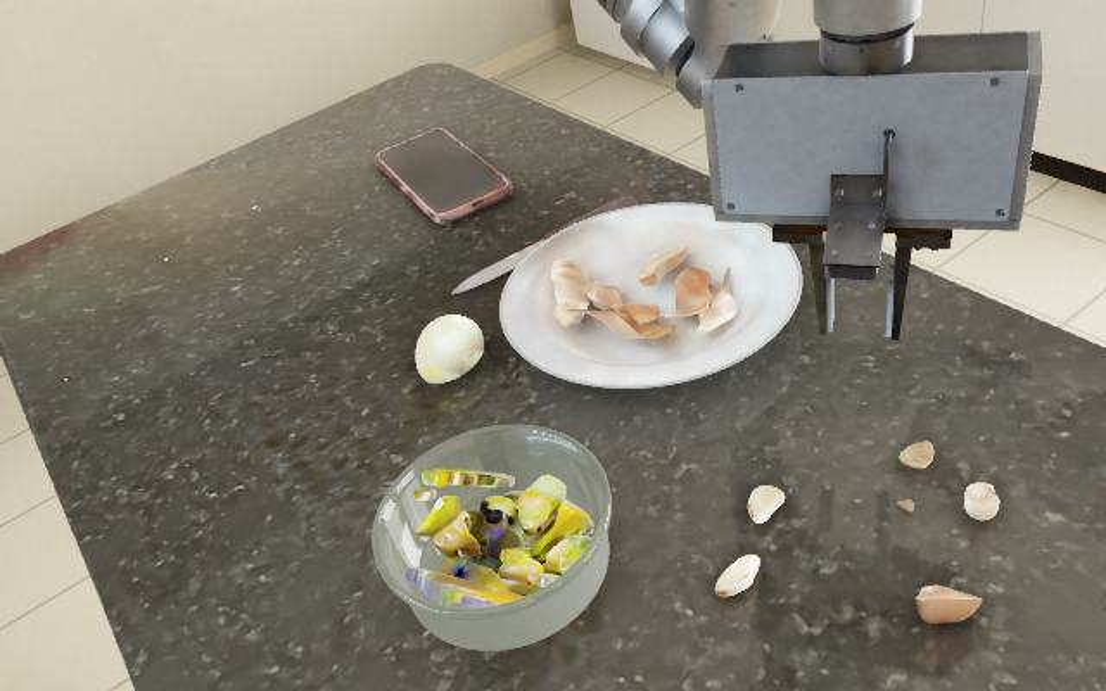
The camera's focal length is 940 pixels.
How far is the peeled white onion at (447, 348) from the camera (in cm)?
71.6
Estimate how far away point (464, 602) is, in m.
0.494
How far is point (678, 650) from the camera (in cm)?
49.7
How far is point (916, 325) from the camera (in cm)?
65.6
